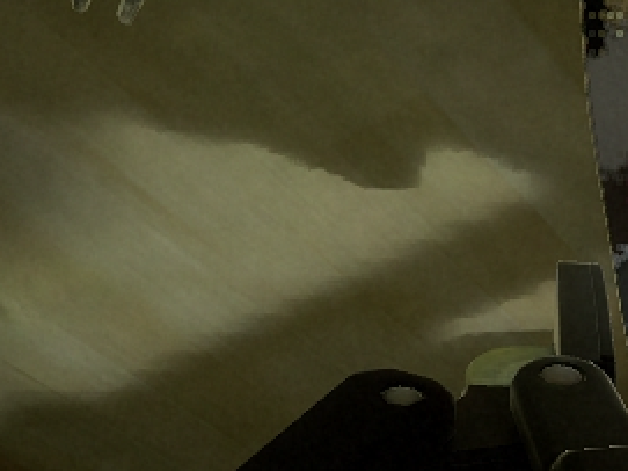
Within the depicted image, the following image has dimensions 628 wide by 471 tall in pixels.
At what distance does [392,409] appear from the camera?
4.58 inches

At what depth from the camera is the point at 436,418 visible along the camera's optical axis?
115mm

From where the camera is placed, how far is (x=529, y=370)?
4.81 inches

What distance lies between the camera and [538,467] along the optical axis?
108mm

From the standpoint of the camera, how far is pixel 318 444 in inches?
4.35

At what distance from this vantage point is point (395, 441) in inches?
4.38

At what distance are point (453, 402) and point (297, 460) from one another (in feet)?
0.07

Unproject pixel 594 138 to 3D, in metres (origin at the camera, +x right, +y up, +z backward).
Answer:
(0.050, 0.018, -0.188)

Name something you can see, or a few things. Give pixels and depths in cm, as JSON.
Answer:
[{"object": "knife", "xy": [626, 5], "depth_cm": 16.7}]

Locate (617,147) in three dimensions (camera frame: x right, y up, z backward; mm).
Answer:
(55, 16, -188)

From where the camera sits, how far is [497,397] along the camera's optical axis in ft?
0.42

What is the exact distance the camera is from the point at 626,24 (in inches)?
6.68
